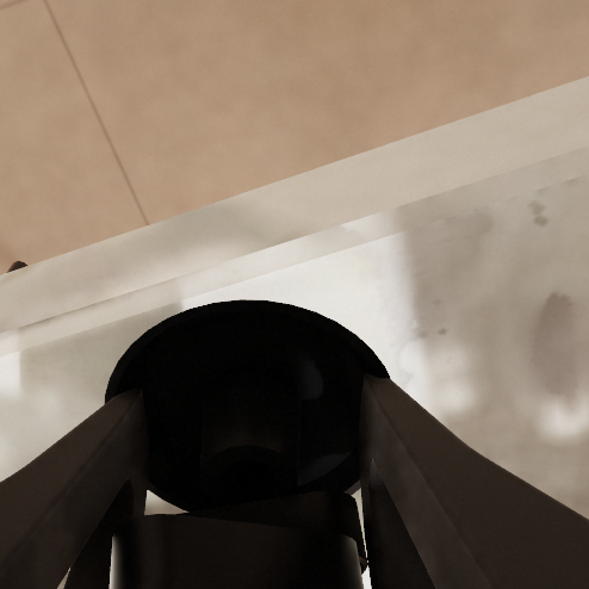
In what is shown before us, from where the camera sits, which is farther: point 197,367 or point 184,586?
point 197,367

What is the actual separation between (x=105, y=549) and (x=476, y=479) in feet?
0.183

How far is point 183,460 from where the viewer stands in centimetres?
11.5

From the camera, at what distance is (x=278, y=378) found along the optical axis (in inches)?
4.17

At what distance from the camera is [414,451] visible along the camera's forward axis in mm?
74

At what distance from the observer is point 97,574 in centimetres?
9.3

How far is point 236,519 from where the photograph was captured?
95 mm

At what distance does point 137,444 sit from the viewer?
0.103m

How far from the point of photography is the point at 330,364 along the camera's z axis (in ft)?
0.347

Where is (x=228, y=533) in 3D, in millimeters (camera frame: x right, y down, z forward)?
(-8, 28, 78)

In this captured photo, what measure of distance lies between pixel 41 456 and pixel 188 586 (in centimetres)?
2.4

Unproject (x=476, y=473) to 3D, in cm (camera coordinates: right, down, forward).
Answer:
(1.8, 1.8, 6.9)

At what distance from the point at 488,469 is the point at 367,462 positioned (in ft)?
0.111

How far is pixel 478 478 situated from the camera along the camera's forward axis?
2.65 inches

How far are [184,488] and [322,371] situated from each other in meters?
0.033

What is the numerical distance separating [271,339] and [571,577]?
0.060m

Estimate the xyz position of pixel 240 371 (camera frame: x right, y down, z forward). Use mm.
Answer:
(-8, 12, 106)

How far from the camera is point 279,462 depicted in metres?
0.094

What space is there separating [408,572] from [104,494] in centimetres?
4.2

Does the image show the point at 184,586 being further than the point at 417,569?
No

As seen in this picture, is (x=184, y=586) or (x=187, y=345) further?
(x=187, y=345)
